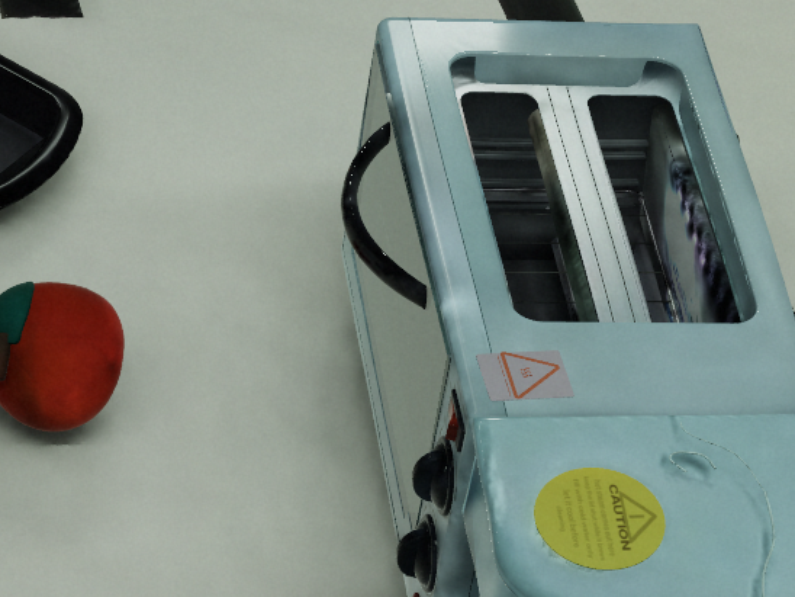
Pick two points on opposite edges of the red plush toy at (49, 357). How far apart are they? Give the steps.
Physical size ≈ 7.9 cm
Opposite edges: (49, 282), (49, 431)
Size in the image = 431 - 282 = 149 px
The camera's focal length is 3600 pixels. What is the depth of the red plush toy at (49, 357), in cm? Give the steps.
Depth = focal length * physical size / size in the image = 3600 * 7.9 / 149 = 190.9 cm
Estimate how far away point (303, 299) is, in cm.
206.6
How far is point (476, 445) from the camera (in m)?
1.705
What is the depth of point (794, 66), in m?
2.319
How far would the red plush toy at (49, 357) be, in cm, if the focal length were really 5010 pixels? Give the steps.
Depth = focal length * physical size / size in the image = 5010 * 7.9 / 149 = 265.6 cm
